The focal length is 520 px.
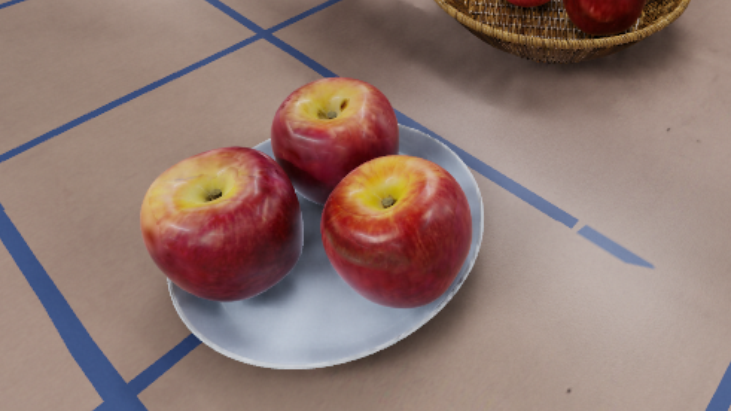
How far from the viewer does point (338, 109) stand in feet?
1.104

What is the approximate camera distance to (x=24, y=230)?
41.0 cm

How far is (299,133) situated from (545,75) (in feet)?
0.767

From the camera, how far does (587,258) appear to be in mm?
307

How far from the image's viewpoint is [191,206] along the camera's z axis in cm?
28.9

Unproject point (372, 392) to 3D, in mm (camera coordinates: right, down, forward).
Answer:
(9, 96, 286)

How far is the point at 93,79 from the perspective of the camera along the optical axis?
51.7cm

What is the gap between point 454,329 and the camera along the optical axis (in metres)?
0.297

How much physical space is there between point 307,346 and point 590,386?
154mm

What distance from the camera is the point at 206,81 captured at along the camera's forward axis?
1.616 ft

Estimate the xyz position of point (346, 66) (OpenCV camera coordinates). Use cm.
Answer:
(-1.0, -12.6, 47.8)

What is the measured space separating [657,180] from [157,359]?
32.9 centimetres

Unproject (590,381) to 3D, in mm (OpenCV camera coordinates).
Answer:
(121, 94, 261)

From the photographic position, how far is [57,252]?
0.392m

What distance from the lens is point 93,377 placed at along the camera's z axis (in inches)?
12.90

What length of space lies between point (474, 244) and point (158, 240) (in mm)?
161

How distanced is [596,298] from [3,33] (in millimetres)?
593
